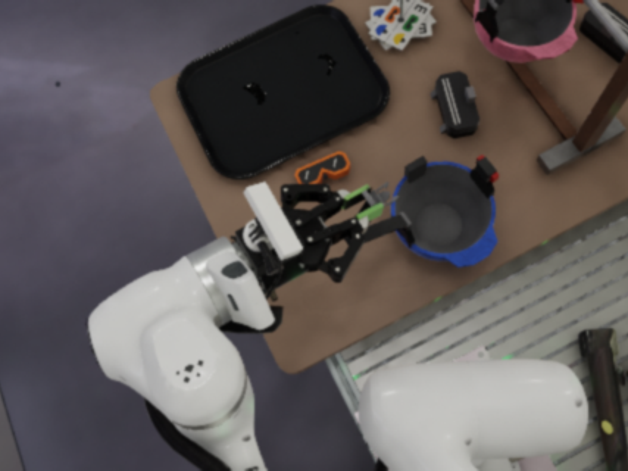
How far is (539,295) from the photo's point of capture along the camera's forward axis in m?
1.099

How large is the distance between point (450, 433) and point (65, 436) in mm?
1532

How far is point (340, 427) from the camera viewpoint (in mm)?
1785

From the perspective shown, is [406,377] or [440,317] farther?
[440,317]

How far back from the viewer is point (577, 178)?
1034 millimetres

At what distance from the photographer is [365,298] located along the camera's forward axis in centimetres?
100.6

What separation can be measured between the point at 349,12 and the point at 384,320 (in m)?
0.592

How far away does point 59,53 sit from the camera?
231.0cm

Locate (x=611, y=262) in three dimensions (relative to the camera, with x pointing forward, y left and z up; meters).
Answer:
(1.111, -0.533, -0.049)

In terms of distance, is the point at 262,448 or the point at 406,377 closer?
the point at 406,377

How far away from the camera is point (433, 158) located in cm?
107.1

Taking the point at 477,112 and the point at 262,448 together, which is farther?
the point at 262,448

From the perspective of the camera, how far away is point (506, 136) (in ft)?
3.513

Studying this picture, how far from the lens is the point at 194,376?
23.74 inches

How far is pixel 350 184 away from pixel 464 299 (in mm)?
291

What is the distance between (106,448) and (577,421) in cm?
152.5

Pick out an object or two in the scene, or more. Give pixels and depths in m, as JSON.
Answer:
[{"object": "black tray", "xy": [277, 121], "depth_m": 1.120}, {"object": "rack", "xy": [611, 128], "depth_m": 1.030}, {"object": "blue round container", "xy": [437, 208], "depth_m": 1.033}, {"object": "card", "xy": [381, 31], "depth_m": 1.141}]

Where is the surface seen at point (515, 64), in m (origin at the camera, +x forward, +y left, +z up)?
(1.103, -0.358, 0.304)
